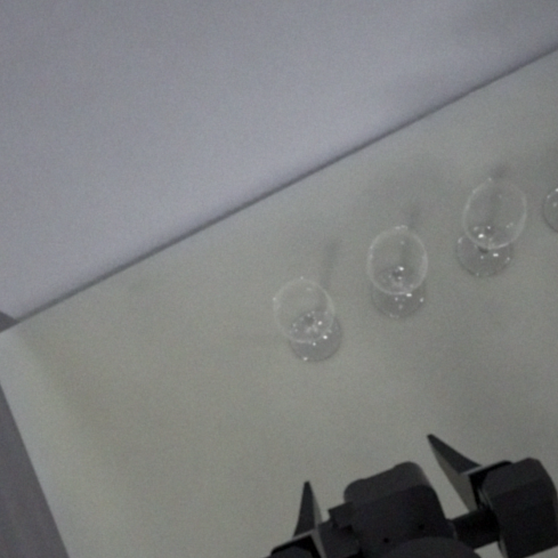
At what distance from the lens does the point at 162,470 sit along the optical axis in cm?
86.5

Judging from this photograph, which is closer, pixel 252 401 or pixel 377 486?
pixel 377 486

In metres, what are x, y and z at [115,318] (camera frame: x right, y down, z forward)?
(-0.185, 0.045, 0.922)

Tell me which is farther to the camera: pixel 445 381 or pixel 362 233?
pixel 362 233

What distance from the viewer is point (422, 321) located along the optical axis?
0.87 metres

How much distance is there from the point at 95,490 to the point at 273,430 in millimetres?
205

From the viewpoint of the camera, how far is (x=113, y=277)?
936mm

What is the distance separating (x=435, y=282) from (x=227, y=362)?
9.43 inches

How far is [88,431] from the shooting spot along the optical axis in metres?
0.89

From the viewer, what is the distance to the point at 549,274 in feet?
2.84

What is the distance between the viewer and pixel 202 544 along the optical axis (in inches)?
32.94

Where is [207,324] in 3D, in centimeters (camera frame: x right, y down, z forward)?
(-8.0, 5.1, 90.4)

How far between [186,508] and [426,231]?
0.39 m

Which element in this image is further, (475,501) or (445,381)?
(445,381)

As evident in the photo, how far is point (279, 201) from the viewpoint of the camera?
933 millimetres

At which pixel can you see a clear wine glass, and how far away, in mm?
(501,208), 813 mm

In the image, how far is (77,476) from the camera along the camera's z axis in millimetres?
876

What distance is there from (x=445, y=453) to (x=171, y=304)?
455mm
